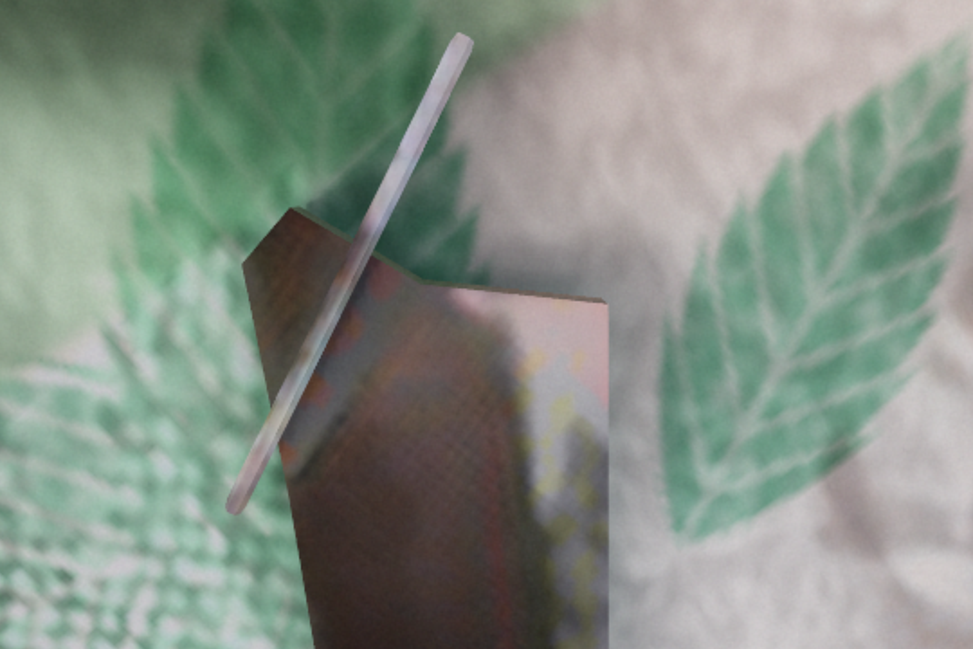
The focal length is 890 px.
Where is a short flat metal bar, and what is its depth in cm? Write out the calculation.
Location: (447, 411)
Opposite edges: (299, 553), (608, 553)
Apparent size = 608 - 299 = 309 px
Physical size ≈ 3.4 cm
Depth = focal length * physical size / apparent size = 890 * 3.4 / 309 = 9.8 cm
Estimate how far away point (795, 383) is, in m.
0.102
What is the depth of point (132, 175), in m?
0.093
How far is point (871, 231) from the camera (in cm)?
9.7
